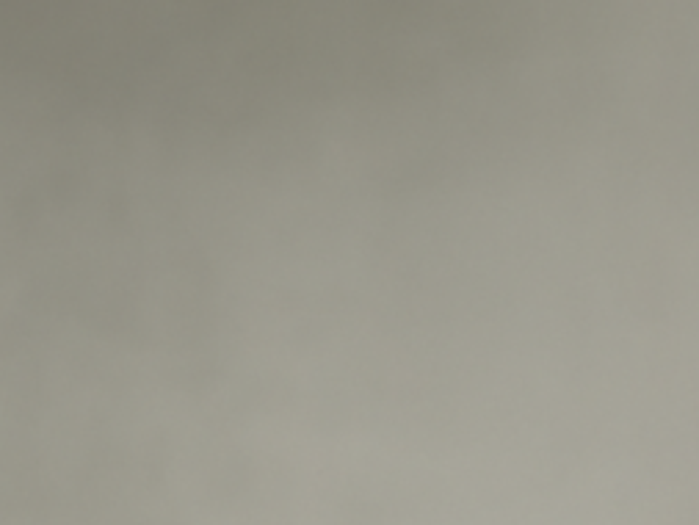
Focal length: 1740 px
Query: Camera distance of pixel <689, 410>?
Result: 6.2 inches
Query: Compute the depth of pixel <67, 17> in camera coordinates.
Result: 6.4 inches
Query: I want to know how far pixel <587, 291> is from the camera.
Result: 6.2 inches
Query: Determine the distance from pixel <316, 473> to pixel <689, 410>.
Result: 1.4 inches
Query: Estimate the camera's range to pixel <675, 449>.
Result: 6.2 inches
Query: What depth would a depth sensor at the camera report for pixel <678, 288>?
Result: 6.1 inches
